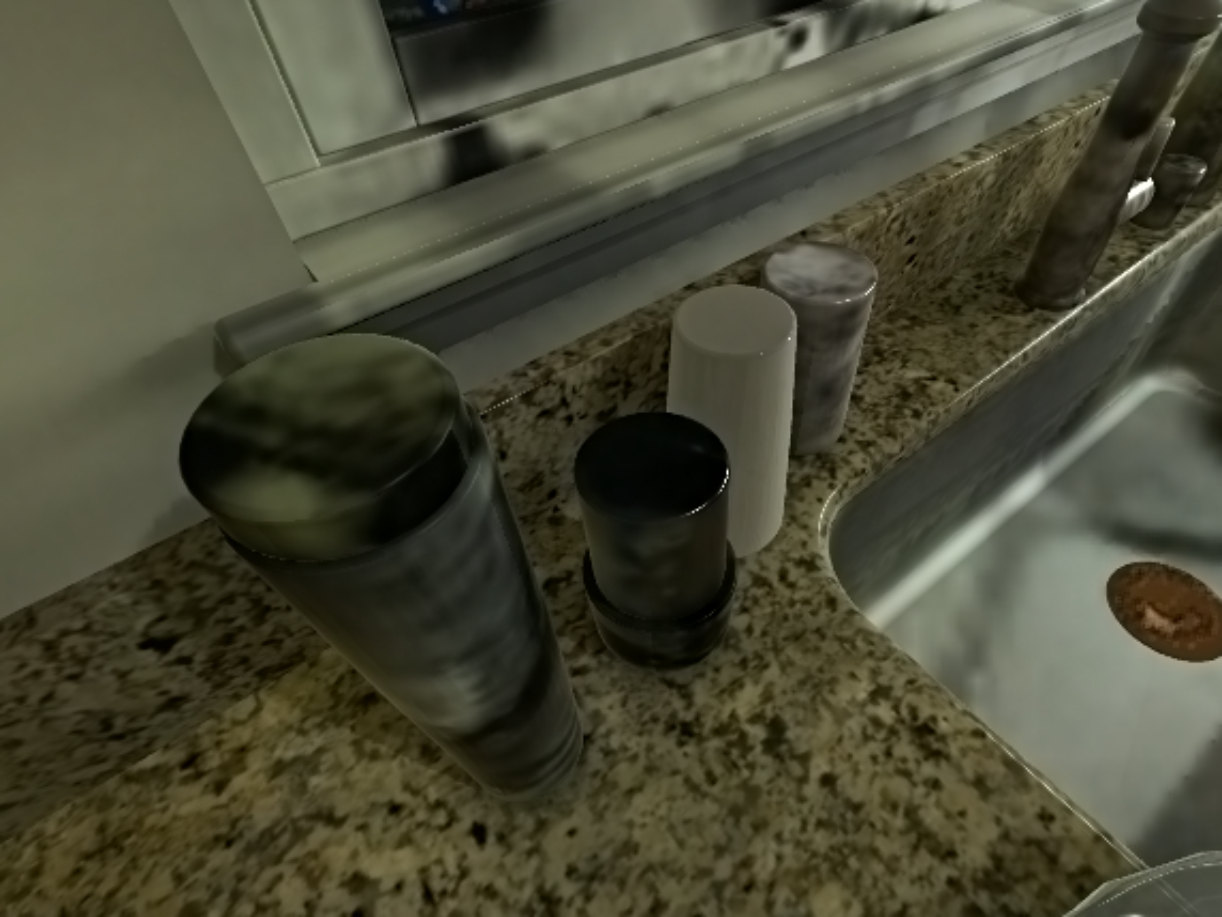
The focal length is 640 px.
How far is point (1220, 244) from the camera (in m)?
0.713
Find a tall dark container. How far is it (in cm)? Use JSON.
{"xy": [392, 584], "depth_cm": 15.4}
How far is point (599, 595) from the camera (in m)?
0.335
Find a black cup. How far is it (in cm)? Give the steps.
Pixel: (637, 580)
Endpoints: (587, 548), (726, 537)
Size in pixels = √((726 − 587)² + (548 − 537)²) = 139 px
Actual size ≈ 6.6 cm
Distance = focal length × actual size / size in pixels = 640 × 6.6 / 139 = 30.4 cm
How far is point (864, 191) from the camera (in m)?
0.477
